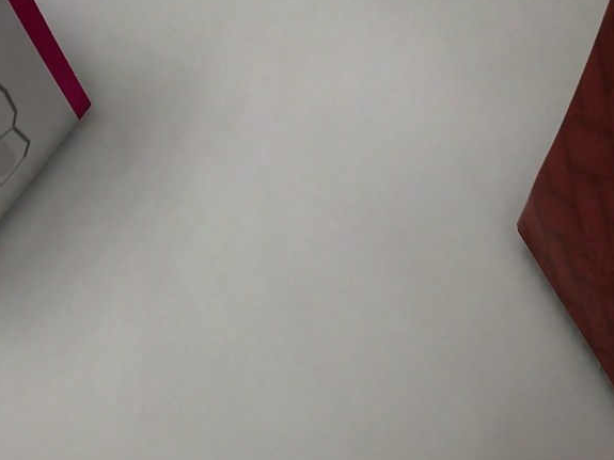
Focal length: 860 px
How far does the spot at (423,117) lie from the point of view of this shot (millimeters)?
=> I'd estimate 241 mm.
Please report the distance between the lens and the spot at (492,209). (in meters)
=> Close to 0.228 m.
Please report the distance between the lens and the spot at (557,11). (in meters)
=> About 0.253 m.
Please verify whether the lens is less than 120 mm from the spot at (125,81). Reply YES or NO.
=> NO
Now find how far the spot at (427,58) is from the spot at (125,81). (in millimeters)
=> That's roughly 87 mm.
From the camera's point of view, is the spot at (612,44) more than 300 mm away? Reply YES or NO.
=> NO
